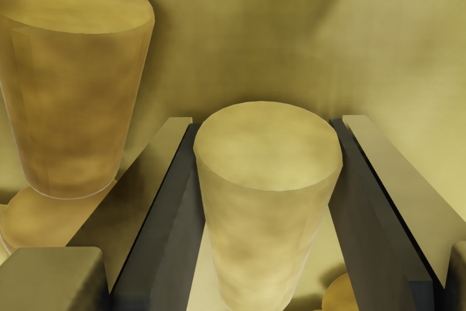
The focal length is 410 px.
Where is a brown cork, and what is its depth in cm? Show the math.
Pixel: (51, 94)
Endpoints: (3, 96), (145, 59)
Size in the image = √((145 - 3)² + (96 - 59)²) = 147 px
Actual size ≈ 2.1 cm
Depth = focal length × actual size / size in the image = 410 × 2.1 / 147 = 5.9 cm
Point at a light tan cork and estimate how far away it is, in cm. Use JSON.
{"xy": [269, 215], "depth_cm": 5.6}
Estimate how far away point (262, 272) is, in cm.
6.5
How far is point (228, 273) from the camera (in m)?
0.069
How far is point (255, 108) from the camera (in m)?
0.069
